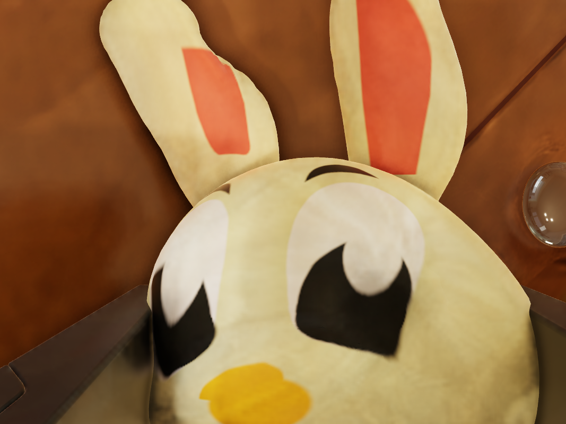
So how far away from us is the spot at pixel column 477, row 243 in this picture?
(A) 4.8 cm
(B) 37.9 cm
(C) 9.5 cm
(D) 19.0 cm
(C) 9.5 cm
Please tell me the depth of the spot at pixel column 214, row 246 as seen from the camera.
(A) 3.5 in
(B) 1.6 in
(A) 3.5 in
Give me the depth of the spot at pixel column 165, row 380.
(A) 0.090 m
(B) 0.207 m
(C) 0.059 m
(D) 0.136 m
(A) 0.090 m
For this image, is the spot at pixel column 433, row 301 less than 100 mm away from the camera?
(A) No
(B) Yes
(B) Yes
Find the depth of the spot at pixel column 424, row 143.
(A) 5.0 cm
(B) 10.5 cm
(B) 10.5 cm
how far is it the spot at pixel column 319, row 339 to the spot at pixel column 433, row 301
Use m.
0.015 m.
